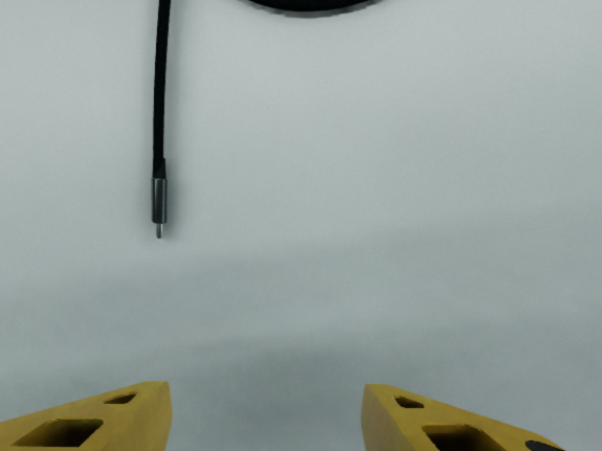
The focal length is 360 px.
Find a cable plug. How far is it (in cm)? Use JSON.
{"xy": [155, 196], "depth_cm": 15.2}
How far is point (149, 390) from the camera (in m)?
0.083
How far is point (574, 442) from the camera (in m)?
0.200
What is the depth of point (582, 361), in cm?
18.8
